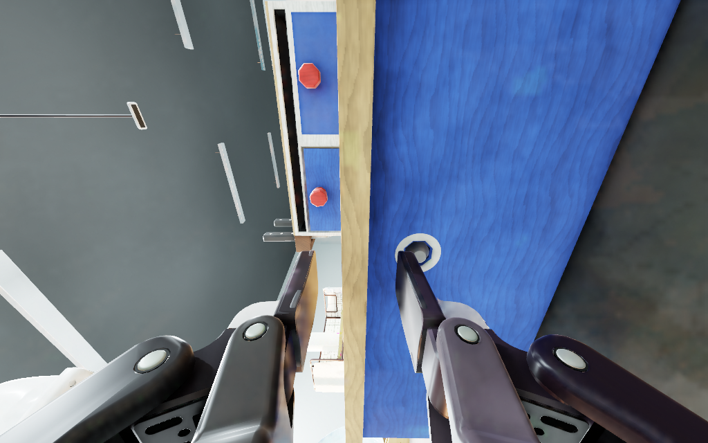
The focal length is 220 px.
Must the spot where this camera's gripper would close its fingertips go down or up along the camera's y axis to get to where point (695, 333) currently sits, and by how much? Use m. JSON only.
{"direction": "down", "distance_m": 0.017}

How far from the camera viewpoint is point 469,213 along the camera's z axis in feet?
0.355

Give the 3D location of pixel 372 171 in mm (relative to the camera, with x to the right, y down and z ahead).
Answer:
(8, -23, 101)

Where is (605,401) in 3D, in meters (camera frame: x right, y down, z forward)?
(0.042, 0.030, 0.037)

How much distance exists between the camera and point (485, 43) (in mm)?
83

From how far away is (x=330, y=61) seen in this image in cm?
34.4

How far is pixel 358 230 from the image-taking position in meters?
0.079

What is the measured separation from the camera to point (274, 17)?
0.323 meters

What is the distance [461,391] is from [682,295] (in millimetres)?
103

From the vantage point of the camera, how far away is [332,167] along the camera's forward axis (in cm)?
41.2

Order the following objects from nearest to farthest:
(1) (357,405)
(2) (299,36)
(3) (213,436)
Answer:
1. (3) (213,436)
2. (1) (357,405)
3. (2) (299,36)

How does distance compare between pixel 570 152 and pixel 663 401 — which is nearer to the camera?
pixel 663 401

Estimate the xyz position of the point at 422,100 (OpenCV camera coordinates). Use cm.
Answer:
(2.8, -4.9, 9.0)

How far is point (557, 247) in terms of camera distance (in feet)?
0.376

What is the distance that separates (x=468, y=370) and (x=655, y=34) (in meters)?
0.136

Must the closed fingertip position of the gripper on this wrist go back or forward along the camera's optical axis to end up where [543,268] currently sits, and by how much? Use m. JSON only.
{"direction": "forward", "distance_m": 0.023}

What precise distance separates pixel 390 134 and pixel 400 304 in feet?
0.229

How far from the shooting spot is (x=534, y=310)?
0.429ft

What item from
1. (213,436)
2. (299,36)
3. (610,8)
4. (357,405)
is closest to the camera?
(213,436)

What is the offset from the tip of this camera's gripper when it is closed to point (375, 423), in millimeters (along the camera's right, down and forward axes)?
(16, 139, 79)

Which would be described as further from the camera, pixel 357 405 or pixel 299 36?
pixel 299 36

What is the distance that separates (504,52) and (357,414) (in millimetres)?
178

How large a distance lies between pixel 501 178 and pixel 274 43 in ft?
1.273

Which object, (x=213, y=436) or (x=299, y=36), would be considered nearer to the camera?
(x=213, y=436)

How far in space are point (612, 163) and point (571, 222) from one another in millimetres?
30

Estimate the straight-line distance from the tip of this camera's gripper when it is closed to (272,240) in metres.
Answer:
0.452

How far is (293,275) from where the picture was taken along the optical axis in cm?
7.3
